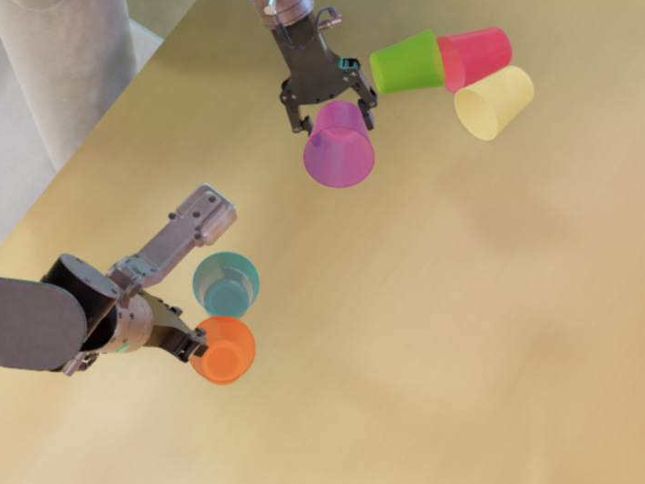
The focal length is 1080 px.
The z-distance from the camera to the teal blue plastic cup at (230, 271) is 1.25 m.
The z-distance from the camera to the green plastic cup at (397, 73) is 1.33 m.
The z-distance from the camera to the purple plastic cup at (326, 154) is 1.18 m.
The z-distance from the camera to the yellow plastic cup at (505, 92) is 1.33 m.
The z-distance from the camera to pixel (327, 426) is 1.24 m.
